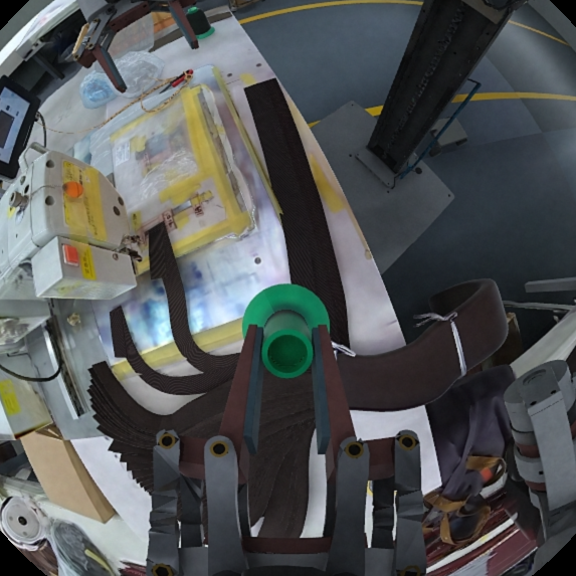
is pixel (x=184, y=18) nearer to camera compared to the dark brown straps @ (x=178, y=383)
Yes.
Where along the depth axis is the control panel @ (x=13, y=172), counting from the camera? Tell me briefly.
Maybe 11 inches.
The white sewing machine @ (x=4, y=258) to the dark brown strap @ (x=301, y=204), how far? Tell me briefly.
Somewhere around 17 inches.
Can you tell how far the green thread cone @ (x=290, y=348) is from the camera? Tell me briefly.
The green thread cone @ (x=290, y=348) sits about 5 inches away.
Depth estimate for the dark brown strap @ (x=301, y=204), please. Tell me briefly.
Looks like 16 inches.
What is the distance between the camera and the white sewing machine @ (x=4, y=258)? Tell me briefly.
About 6 inches from the camera.
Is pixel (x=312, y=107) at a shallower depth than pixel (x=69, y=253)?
No.
